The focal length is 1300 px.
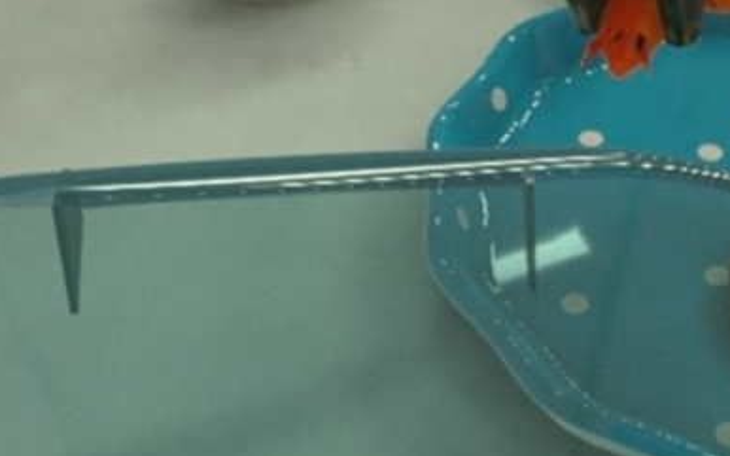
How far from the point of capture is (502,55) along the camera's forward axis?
0.376 meters

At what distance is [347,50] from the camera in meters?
0.427

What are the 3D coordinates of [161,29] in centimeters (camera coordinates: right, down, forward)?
(-7.0, -6.8, 44.5)

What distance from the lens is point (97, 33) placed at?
0.446 metres

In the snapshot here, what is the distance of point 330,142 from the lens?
0.394m

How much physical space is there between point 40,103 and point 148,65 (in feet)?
0.121

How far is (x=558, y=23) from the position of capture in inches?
15.27

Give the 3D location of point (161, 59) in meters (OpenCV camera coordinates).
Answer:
(-0.068, -0.056, 0.432)

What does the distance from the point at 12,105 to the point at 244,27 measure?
0.265ft

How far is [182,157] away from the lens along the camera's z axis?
0.394 metres

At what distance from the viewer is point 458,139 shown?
35.9 cm

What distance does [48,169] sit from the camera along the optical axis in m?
0.396

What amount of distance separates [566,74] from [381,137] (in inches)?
2.34

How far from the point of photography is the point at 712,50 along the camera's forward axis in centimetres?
39.6

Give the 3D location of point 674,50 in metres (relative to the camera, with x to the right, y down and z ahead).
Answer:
(0.096, -0.055, 0.398)

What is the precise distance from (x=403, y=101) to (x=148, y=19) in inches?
4.04
